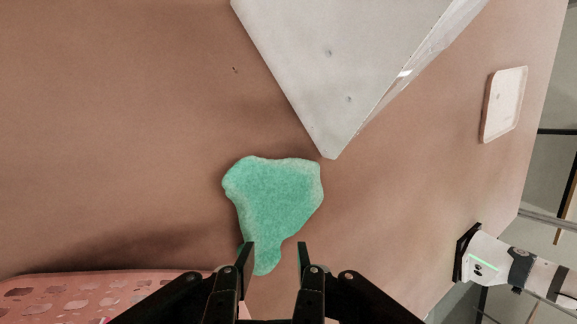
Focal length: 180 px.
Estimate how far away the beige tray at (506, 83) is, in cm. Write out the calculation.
True size ≈ 22.5 cm
Edges: (495, 138), (509, 68)
Size in pixels = √((509 - 495)² + (138 - 68)²) = 71 px
Distance from the camera = focal length · true size / size in pixels = 180 · 22.5 / 71 = 57.0 cm
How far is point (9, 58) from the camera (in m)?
0.143
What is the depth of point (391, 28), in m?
0.104
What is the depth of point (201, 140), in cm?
21.7
